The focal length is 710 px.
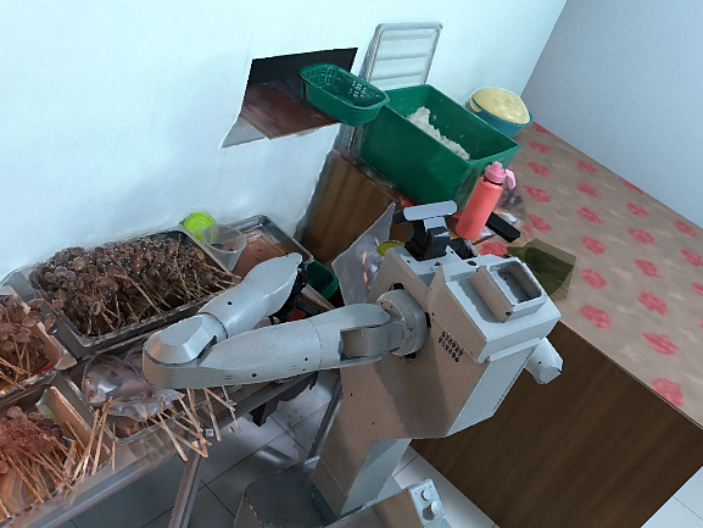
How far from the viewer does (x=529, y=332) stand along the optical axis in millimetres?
1541

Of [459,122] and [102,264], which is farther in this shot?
[459,122]

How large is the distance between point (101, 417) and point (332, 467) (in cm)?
71.3

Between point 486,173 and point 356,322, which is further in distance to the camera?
point 486,173

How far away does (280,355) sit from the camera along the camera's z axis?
1.456 meters

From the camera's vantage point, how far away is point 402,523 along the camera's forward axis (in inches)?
75.21

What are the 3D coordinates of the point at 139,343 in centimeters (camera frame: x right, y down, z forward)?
(-55.4, 20.8, 187.8)

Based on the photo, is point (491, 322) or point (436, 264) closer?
point (491, 322)

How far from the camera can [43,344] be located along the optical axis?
1738 millimetres

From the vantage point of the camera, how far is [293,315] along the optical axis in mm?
2161

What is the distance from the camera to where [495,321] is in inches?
58.36

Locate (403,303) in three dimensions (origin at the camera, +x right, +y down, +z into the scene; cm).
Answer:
(12.2, 9.0, 162.7)

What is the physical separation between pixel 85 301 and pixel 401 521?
3.320ft

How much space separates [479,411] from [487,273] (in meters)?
0.382

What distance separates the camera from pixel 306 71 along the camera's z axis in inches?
91.31

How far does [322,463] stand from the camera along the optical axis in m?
2.117

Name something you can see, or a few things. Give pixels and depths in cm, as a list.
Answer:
- clear plastic cup (216, 239): 226.1 cm

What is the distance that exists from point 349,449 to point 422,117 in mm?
1337
